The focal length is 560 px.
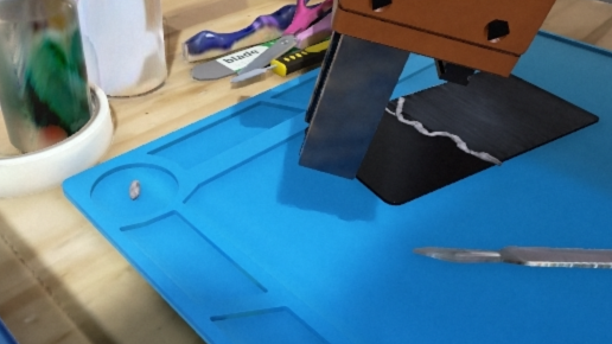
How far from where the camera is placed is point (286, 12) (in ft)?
1.44

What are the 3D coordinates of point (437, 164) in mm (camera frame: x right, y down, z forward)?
(68, -5, 312)

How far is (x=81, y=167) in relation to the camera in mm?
285

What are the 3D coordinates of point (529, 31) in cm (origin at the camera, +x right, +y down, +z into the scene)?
(4.8, -3.1, 13.1)

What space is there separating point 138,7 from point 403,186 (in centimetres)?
18.4

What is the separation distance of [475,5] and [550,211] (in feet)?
0.62

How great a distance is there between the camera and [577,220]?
11.34 inches

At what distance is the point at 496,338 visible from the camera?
0.744 feet

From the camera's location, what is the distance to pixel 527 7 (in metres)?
0.13

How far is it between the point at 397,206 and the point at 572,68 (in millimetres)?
219

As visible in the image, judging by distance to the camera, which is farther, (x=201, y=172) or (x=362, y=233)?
(x=201, y=172)

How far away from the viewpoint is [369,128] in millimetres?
218

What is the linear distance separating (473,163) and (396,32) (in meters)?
0.20

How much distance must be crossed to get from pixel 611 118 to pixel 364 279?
0.22m

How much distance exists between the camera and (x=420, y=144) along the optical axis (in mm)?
326

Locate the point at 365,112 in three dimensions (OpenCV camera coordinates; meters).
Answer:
(0.021, -0.023, 0.214)

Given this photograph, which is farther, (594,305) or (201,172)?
(201,172)

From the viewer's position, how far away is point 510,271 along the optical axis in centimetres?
25.6

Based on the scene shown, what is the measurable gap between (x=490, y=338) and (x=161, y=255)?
13.5 centimetres

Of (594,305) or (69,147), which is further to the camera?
(69,147)

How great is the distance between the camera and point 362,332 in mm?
222
